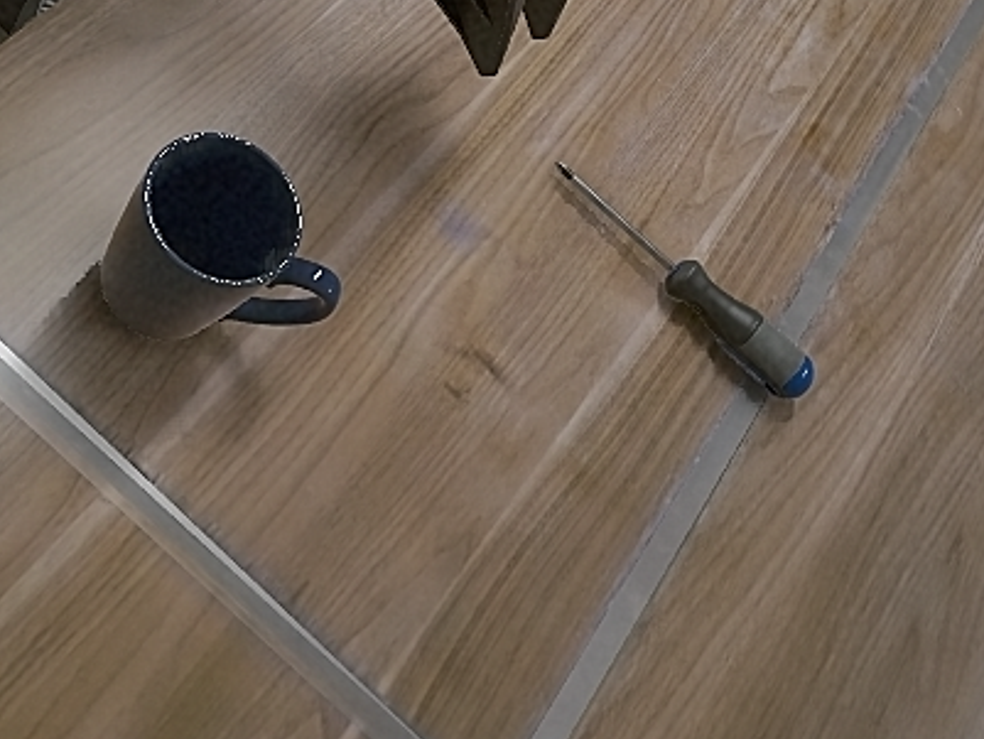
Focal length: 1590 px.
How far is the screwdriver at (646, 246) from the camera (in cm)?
100.4
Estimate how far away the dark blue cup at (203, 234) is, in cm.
83.6
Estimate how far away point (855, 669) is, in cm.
96.8
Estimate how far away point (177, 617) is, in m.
0.799
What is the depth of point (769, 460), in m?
1.008
